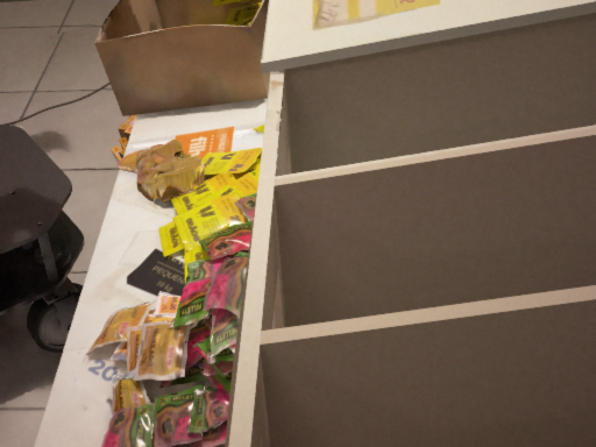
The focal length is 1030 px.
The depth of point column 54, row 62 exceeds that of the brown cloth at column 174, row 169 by 6.1 ft.
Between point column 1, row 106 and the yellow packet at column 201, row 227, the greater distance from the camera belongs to point column 1, row 106.
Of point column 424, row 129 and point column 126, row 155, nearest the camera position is point column 424, row 129.
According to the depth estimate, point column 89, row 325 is 4.6 ft from the camera.
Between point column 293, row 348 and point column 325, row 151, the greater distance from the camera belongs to point column 325, row 151.
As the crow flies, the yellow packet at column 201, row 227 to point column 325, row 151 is 1.2 ft.
